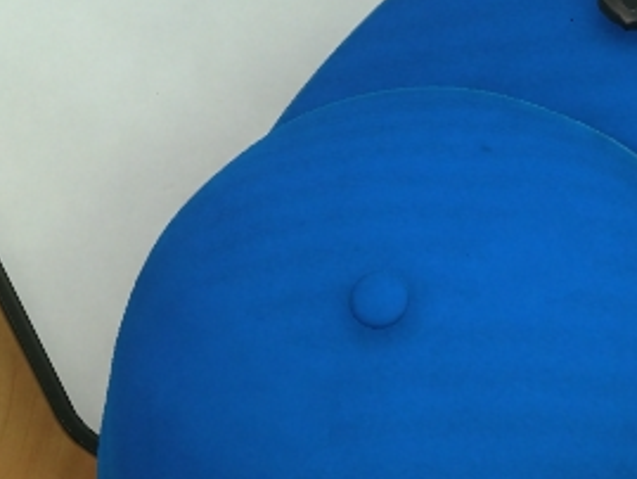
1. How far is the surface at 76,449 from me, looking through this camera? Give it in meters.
Looks like 1.99 meters.
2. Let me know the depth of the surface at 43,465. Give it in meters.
I'd say 1.98 meters.
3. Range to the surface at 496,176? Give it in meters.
It's about 1.63 meters away.
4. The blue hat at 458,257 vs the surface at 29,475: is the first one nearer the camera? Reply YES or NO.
YES
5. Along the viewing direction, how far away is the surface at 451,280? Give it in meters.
Somewhere near 1.61 meters.
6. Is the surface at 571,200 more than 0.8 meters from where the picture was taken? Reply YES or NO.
YES
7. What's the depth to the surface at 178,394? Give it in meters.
Estimated at 1.63 meters.
